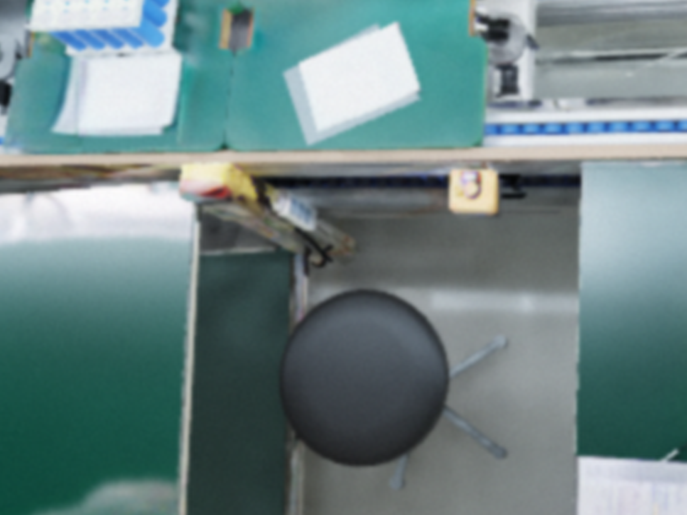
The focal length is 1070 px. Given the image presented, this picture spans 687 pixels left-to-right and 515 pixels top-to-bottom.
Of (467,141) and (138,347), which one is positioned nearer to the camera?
(467,141)

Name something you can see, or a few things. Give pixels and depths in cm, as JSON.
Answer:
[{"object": "white paper sheet", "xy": [315, 87], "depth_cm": 196.9}]

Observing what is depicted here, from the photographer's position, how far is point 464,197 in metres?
1.84

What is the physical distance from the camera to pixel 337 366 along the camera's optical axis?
6.919 feet

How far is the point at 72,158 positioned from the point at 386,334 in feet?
2.35

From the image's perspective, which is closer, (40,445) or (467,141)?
(467,141)

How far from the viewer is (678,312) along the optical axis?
1.73 meters

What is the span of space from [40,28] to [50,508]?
0.90 metres

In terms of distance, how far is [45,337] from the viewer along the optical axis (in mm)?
2104

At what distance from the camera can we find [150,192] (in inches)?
82.32

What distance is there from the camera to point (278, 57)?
79.10 inches

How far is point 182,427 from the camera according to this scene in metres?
1.98

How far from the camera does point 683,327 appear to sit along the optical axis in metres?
1.72

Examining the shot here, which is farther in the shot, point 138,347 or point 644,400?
point 138,347

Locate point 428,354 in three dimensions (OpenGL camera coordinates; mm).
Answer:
(163, -184, -2059)

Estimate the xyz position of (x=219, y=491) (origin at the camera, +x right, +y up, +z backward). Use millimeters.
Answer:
(-290, -547, -2562)

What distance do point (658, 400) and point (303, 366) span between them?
0.72 metres

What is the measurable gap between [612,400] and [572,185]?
58.3cm
